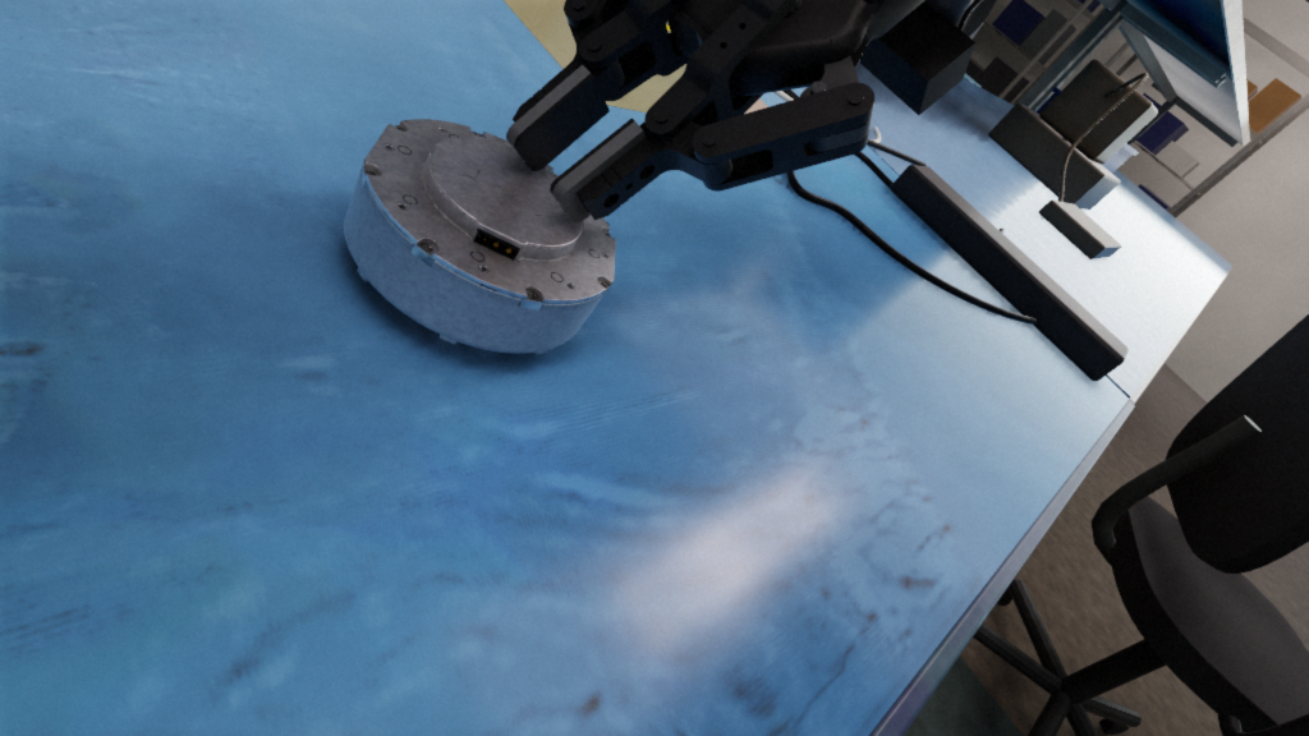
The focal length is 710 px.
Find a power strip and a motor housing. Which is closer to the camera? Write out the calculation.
Power strip: pixel (1047, 303), depth: about 68.7 cm
Motor housing: pixel (492, 222), depth: about 23.3 cm
Depths: 23.3 < 68.7
Closer to the camera: motor housing
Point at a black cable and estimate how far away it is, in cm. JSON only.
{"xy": [904, 262], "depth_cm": 59.7}
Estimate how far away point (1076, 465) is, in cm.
50.5
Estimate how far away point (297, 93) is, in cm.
30.1
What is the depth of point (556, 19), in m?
0.546
